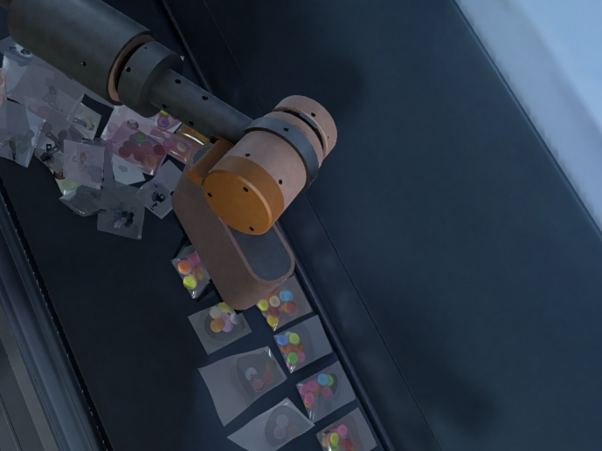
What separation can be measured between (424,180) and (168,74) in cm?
27.9

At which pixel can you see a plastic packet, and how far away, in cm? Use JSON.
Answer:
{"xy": [57, 93], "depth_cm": 69.3}

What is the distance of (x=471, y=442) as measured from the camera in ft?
2.064

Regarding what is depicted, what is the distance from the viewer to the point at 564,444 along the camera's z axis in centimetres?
53.8

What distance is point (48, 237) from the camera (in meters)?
0.642

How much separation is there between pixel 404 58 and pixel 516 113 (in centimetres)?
12.6

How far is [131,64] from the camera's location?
399 mm

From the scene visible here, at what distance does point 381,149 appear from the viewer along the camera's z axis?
0.614m

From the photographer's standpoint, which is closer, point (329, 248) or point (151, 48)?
point (151, 48)

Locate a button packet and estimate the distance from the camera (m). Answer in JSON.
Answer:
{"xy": [313, 342], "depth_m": 0.740}

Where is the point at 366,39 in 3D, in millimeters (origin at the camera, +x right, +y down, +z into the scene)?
(65, -185, 589)

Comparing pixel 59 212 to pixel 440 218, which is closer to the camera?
pixel 440 218

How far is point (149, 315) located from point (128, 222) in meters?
0.113

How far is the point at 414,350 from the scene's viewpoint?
0.658 meters

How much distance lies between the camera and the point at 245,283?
52.9cm

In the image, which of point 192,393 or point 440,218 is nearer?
point 440,218

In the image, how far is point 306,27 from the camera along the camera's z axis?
2.134ft

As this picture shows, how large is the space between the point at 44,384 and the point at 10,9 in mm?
372

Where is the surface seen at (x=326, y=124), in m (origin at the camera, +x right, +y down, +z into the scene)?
(0.018, -0.071, 0.412)
